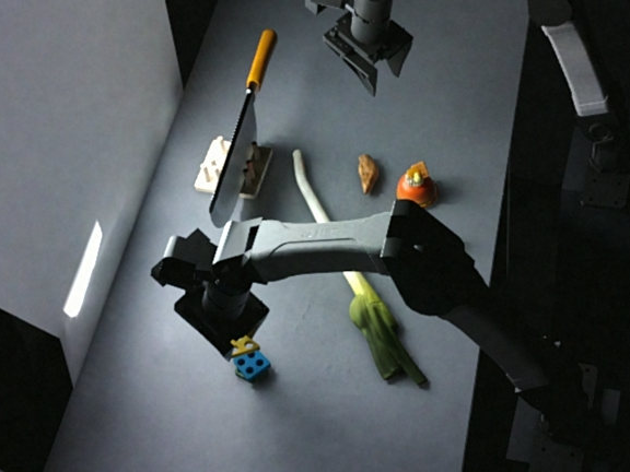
**The kitchen knife at column 219, row 213: more than 1 m from the lens or not? (yes/no)**
Yes

**Estimate, in the real 3D scene, the distance from pixel column 417, row 134 to the blue block at column 256, row 368. Round it.**
About 0.5 m

**Give me the range from the camera to the blue block at column 256, row 368. Round it.**
About 1.9 m

**Compare the orange toy cake at column 422, row 185 with pixel column 570, row 455: which one is closer to the camera?**
Pixel column 570, row 455

**The long vegetable at column 368, row 309 — depth? Round it.**
About 1.9 m

**What is the distance between the camera and pixel column 345, row 161? Round it.**
About 2.1 m

**am i right that pixel column 417, row 134 is further from camera than pixel column 514, row 427
(yes/no)**
Yes

**Depth check: is pixel column 382, row 58 in front of pixel column 628, row 423 from the camera's point of view? (yes/no)**
Yes

